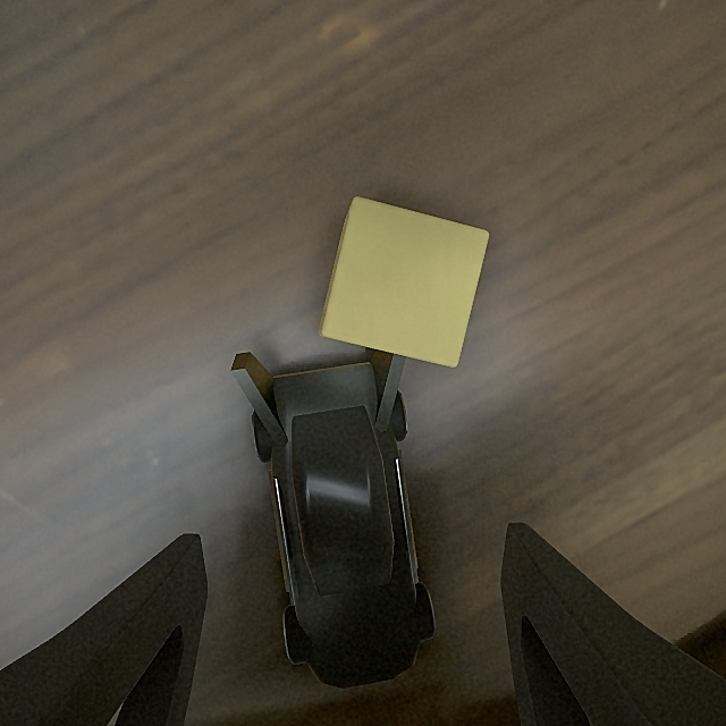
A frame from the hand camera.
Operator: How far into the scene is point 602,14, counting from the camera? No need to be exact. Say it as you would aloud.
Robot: Fourteen centimetres.
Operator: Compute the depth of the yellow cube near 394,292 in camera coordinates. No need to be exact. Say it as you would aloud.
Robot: Eleven centimetres.
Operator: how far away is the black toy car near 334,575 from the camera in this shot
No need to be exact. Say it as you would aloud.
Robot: Thirteen centimetres.
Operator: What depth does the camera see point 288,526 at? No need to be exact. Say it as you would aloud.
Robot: Thirteen centimetres.
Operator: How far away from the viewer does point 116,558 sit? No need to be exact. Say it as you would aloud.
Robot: Fourteen centimetres.
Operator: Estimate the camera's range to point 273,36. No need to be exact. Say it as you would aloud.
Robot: Fourteen centimetres.
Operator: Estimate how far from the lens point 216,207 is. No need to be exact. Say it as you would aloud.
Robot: Fourteen centimetres.
